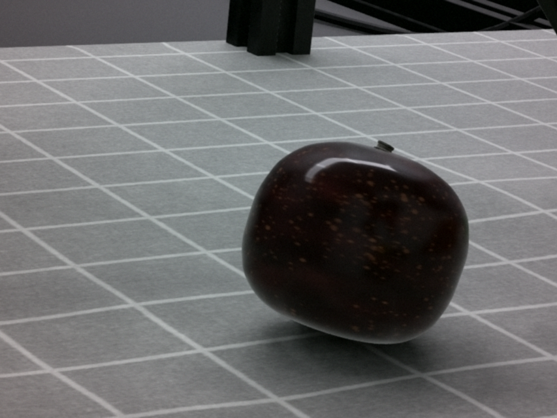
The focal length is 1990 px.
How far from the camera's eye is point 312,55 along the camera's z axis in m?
0.949

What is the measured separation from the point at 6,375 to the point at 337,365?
9.3cm

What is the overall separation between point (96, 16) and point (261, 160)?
0.436 metres

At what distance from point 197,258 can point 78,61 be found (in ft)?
0.904

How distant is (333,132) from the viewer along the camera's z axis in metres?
0.808

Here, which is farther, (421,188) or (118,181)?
(118,181)

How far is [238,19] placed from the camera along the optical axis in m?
0.948

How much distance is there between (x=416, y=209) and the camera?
0.538 meters

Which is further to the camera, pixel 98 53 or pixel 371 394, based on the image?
pixel 98 53

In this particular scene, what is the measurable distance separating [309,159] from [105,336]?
0.076m

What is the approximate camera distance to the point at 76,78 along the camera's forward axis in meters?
0.854

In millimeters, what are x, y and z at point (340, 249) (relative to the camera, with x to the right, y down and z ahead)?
(17, 11, 533)

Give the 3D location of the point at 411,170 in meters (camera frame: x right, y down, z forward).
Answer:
(0.037, -0.011, 0.548)

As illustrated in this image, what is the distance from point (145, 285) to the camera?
1.968ft

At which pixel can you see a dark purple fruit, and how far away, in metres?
[343, 235], 0.532 metres

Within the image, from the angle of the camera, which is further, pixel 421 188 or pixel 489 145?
pixel 489 145

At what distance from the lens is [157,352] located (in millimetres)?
548

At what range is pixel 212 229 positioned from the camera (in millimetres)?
663
